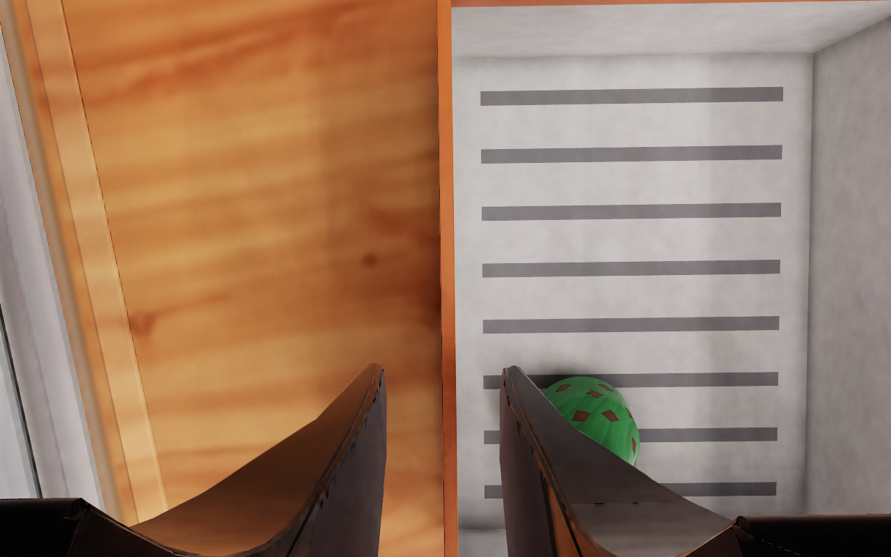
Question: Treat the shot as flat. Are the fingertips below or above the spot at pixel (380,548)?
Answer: above

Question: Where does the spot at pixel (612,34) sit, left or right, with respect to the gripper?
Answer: right

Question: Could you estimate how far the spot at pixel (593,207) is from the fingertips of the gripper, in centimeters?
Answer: 9.0cm

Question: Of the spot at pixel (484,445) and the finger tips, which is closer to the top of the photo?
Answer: the finger tips

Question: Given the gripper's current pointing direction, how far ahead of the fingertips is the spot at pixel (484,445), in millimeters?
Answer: 27mm

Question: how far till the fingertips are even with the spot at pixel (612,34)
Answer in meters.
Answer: 0.086m

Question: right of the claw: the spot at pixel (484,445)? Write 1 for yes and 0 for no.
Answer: 1

